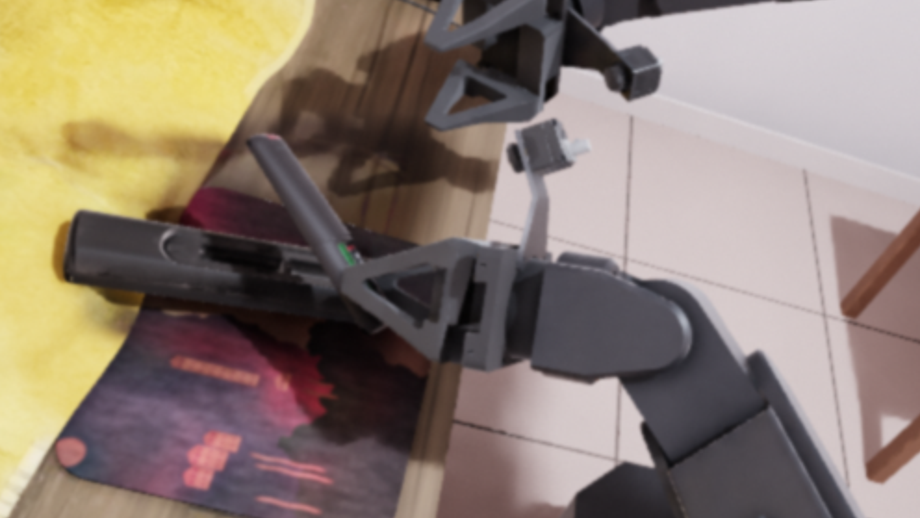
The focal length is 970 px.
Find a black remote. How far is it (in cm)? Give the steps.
Pixel: (253, 275)
Edges: (207, 302), (217, 232)
Size in the image = √((217 - 207)² + (302 - 232)²) = 71 px
Real size ≈ 4.4 cm
Depth = focal length · real size / size in the image = 970 · 4.4 / 71 = 60.1 cm
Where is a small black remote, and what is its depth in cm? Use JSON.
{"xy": [290, 181], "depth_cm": 55.3}
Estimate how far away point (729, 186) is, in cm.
209.5
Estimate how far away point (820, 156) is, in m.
2.194
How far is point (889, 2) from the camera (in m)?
1.909
